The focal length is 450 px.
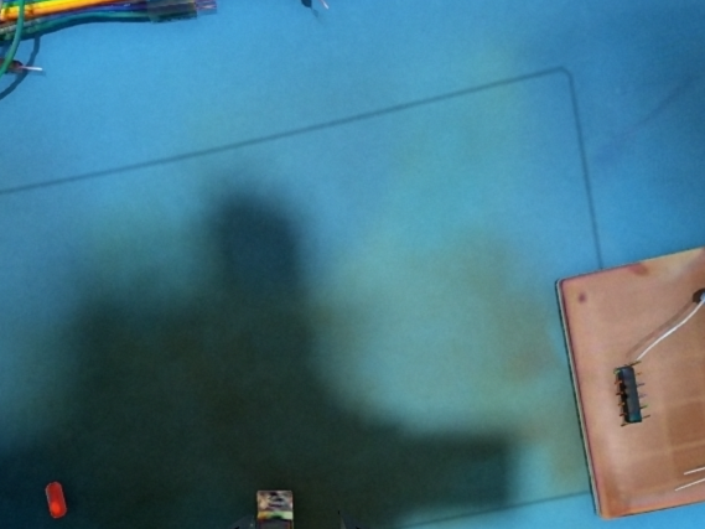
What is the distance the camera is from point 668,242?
0.142 meters

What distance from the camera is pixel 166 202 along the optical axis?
0.412ft

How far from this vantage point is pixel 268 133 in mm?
130

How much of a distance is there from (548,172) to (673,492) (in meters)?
0.098

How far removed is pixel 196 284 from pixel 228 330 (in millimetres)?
16

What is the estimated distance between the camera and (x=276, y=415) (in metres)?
0.126

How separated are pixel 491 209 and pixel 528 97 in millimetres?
32

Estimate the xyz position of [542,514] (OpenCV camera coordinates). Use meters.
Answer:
(0.055, 0.075, 0.134)

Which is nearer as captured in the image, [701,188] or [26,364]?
[26,364]

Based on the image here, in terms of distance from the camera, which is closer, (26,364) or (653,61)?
(26,364)

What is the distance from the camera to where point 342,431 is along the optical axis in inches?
5.03

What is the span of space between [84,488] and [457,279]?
4.93 inches

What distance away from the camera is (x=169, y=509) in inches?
4.73

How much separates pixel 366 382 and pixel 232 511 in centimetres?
5.5

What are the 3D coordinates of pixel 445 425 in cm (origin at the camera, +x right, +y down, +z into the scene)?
(2.6, 4.8, 13.2)

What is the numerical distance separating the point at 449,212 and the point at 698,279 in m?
0.070

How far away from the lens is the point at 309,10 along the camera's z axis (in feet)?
0.437

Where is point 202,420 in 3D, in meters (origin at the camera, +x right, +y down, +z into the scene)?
(-0.044, 0.046, 0.123)

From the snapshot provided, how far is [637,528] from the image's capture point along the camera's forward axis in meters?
0.137

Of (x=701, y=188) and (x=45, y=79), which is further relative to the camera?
(x=701, y=188)

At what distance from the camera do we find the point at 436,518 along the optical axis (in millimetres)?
130
